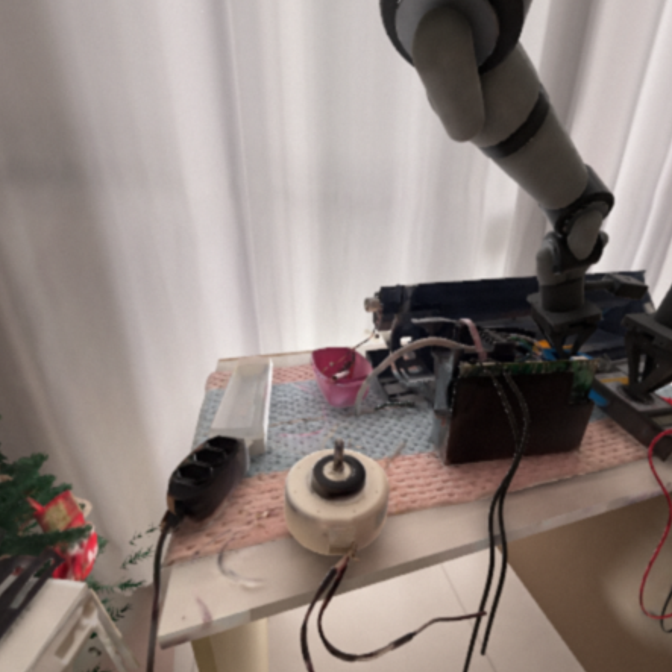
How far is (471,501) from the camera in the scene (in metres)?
0.318

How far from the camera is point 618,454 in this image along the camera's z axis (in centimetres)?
37.0

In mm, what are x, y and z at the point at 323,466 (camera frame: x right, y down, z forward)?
(-9, 116, 282)

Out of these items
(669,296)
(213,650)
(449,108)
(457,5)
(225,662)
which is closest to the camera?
(457,5)

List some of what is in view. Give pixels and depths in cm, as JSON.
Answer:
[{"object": "black power strip", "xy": [216, 469], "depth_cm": 31.7}, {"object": "white fan motor", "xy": [331, 496], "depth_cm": 25.8}, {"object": "translucent plastic box", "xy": [249, 392], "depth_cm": 45.3}, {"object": "black control box", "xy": [519, 408], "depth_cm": 34.5}]

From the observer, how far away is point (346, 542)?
244mm

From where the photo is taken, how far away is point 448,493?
0.324 meters

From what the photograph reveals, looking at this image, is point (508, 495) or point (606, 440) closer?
point (508, 495)

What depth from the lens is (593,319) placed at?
44.3cm

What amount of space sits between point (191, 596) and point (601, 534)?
0.844m

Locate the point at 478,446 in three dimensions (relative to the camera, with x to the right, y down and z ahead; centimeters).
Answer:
(16.1, 12.9, 35.6)

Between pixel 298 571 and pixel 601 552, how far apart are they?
795 mm

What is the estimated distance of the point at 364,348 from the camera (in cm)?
72.3

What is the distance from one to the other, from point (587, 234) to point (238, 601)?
0.492m

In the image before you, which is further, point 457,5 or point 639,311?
point 639,311

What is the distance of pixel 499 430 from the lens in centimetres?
35.1

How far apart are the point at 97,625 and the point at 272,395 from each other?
0.301 m

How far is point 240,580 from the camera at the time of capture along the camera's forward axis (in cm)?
25.7
